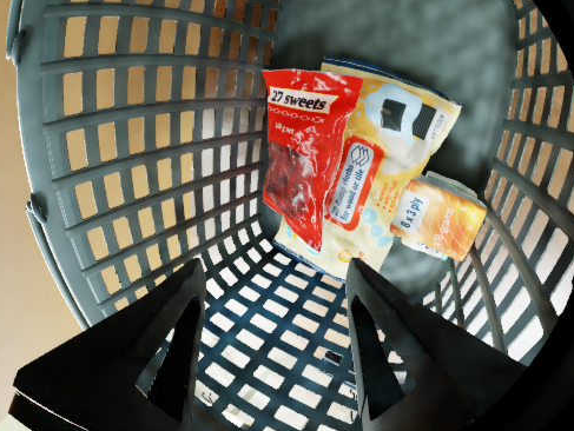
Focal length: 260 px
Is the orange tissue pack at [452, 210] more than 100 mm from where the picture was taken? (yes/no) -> Yes
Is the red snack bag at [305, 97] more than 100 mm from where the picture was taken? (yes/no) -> Yes
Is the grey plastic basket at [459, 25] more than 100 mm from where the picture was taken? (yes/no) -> Yes
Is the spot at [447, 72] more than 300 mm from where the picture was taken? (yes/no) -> No
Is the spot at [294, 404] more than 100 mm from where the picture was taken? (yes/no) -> Yes
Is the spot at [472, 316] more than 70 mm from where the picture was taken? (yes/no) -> Yes
